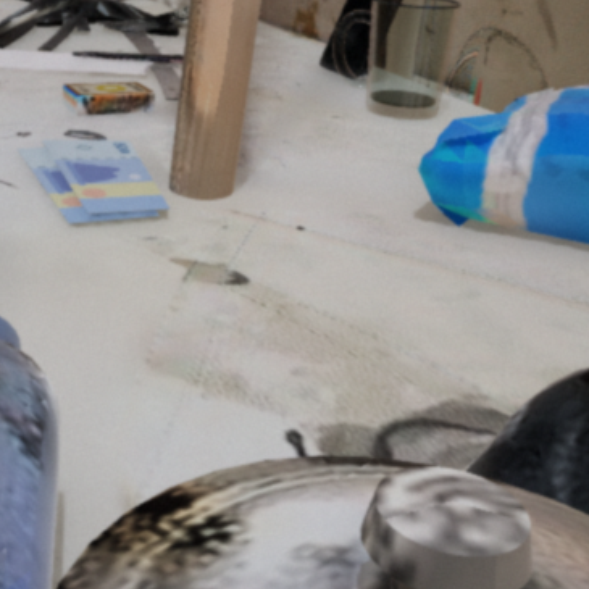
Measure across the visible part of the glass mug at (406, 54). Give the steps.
Actual span ≈ 8.9 cm
Edges: (334, 39), (448, 64)
Span in the image = sqrt((448 - 334)^2 + (64 - 39)^2) = 117 px
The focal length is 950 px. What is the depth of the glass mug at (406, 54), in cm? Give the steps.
Depth = focal length * actual span / span in the image = 950 * 8.9 / 117 = 72.3 cm
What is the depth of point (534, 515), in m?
0.14
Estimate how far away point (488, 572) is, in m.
0.10
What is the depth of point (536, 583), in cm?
11.3
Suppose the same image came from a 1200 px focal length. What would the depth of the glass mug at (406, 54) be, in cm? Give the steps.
Depth = focal length * actual span / span in the image = 1200 * 8.9 / 117 = 91.3 cm
